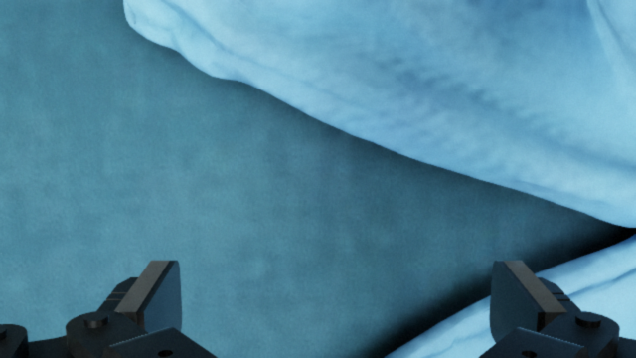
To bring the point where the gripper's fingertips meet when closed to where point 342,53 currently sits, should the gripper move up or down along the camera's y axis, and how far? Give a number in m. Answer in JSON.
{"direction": "up", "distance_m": 0.081}

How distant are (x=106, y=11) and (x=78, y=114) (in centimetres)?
4.9

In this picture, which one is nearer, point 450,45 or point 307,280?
point 450,45

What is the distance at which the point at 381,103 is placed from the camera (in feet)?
0.86

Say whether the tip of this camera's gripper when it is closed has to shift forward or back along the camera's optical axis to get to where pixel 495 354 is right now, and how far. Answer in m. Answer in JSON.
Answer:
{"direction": "back", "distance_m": 0.076}

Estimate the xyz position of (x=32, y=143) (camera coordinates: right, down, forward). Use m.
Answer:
(-0.134, -0.017, 0.310)

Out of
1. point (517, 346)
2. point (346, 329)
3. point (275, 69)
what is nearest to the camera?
point (517, 346)

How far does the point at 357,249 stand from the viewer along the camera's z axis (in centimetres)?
31.3

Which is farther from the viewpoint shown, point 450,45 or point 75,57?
point 75,57

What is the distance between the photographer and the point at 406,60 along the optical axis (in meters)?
0.27

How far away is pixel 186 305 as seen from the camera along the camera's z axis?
323 millimetres

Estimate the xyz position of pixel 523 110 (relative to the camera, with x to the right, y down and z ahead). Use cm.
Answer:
(8.6, -2.8, 27.6)

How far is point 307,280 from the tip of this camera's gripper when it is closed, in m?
0.13

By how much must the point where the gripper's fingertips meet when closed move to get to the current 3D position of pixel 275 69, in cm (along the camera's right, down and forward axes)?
(-2.2, -7.4, 7.4)

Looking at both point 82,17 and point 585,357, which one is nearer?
point 585,357

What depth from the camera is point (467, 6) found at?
273 mm

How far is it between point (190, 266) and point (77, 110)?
0.294 ft

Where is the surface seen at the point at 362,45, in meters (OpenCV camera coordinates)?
(0.018, -0.054, 0.268)

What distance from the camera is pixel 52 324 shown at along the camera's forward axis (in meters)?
0.33

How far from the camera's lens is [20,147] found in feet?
1.02

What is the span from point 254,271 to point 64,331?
0.10m

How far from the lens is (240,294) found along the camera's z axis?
0.32m

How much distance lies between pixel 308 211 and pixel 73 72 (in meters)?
0.12

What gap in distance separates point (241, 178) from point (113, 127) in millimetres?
64

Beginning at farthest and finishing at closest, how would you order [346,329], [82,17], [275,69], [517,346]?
[346,329]
[82,17]
[275,69]
[517,346]

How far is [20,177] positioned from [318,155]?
0.466ft

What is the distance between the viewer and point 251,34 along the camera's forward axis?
262 mm
